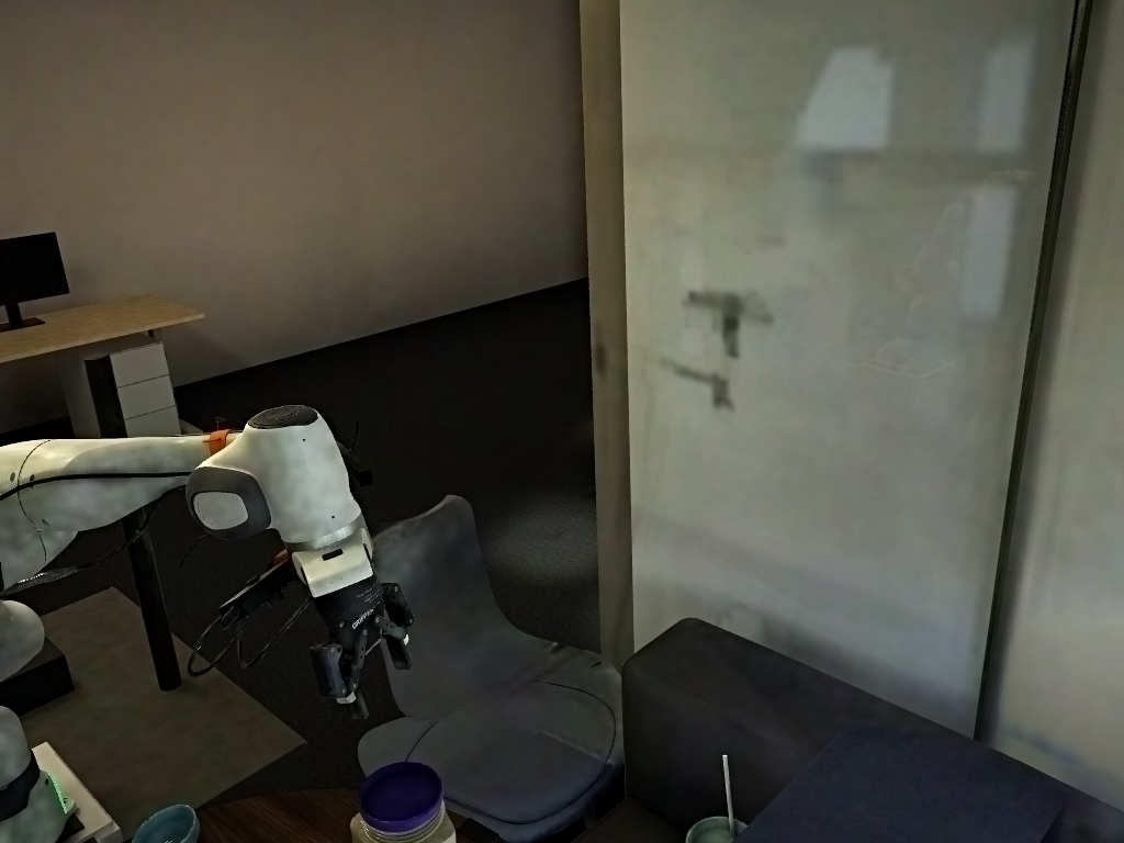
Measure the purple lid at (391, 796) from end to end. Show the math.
Real span ≈ 9.8 cm
Edges: (357, 796), (442, 796)
Span in the image = 442 - 357 = 85 px
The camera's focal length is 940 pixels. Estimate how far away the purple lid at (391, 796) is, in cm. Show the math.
Distance = focal length × real span / span in the image = 940 × 9.8 / 85 = 108.4 cm
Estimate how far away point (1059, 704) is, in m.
1.819
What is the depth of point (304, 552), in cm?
98.0
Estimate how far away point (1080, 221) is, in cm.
155.0
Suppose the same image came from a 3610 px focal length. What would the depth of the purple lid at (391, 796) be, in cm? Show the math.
Distance = focal length × real span / span in the image = 3610 × 9.8 / 85 = 416.2 cm
